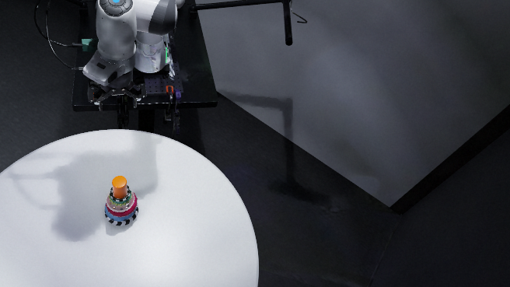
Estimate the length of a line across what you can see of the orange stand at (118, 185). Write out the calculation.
Real span ~ 7.0 cm
Opposite edges: (118, 175), (120, 198)
Apparent span = sqrt((120 - 118)**2 + (198 - 175)**2) = 23 px
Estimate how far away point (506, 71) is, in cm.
172.9
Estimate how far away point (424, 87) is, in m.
2.010
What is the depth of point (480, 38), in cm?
172.2
